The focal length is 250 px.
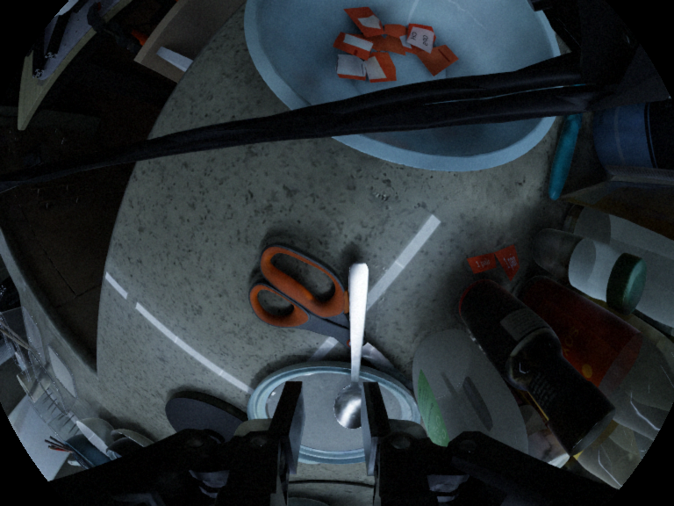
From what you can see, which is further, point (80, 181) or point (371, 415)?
point (80, 181)

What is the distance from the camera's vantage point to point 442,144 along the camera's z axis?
13.1 cm

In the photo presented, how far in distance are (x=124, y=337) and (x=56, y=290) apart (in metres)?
0.362

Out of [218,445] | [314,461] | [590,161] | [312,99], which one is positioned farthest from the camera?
[314,461]

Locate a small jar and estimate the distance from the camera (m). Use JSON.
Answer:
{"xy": [578, 266], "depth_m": 0.126}

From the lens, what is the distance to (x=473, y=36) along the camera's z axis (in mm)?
122

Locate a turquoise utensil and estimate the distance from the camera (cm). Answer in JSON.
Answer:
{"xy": [567, 152], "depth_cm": 15.3}

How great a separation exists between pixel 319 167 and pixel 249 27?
4.38 inches

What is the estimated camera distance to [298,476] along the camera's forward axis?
294mm

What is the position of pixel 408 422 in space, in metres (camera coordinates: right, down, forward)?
(0.024, 0.058, 0.071)

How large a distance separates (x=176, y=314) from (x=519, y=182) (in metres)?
0.350

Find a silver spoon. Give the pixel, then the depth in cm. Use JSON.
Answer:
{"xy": [347, 415], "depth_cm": 23.2}

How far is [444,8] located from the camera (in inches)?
4.62

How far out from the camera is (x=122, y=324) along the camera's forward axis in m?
0.228

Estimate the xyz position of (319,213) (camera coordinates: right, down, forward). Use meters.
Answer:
(-0.014, -0.030, 0.190)

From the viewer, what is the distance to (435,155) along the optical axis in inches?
3.95

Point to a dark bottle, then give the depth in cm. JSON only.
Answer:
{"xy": [493, 322], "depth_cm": 14.6}

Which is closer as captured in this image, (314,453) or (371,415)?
(371,415)

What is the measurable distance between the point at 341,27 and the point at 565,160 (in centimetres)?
22.3

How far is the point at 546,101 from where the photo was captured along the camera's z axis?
3.0 centimetres

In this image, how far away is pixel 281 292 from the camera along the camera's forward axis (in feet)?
0.617
